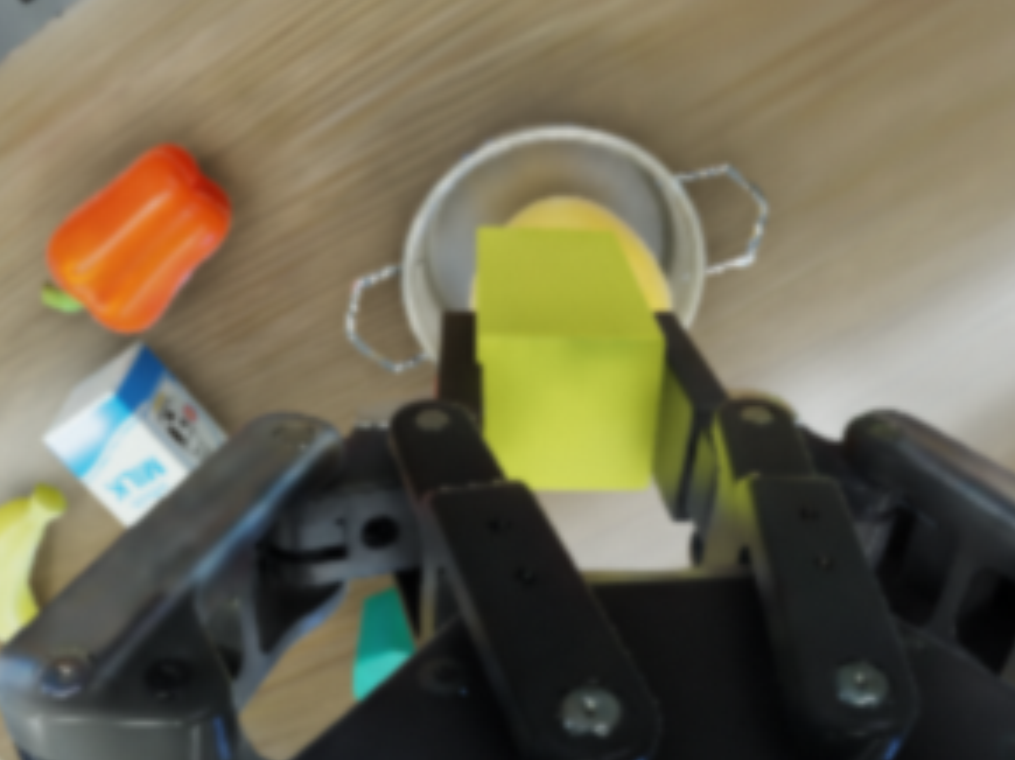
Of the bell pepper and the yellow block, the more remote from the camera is the bell pepper.
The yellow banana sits 37.7cm from the camera.
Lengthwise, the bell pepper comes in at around 6.7cm.
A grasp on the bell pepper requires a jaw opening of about 4.1cm.
